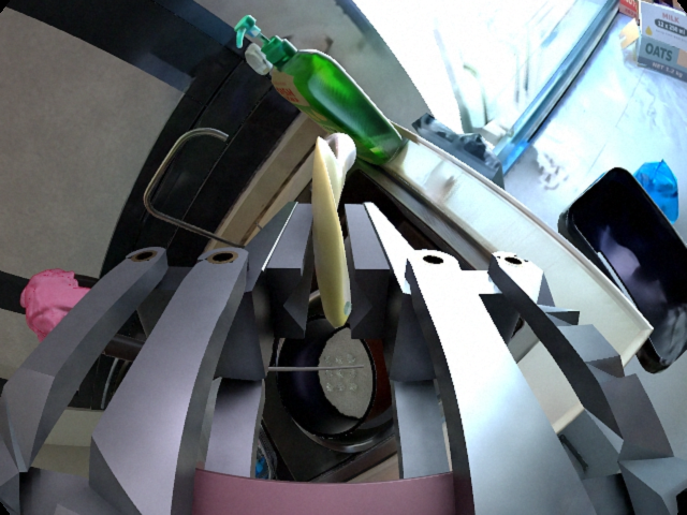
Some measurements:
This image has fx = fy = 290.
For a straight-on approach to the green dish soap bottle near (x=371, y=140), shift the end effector 5.6 centimetres to the right and 3.5 centimetres up.
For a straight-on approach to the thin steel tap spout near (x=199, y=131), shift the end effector 16.2 centimetres to the left and 5.7 centimetres up.
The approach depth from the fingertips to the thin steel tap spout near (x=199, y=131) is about 22.6 centimetres.
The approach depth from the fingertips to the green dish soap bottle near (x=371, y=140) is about 30.1 centimetres.
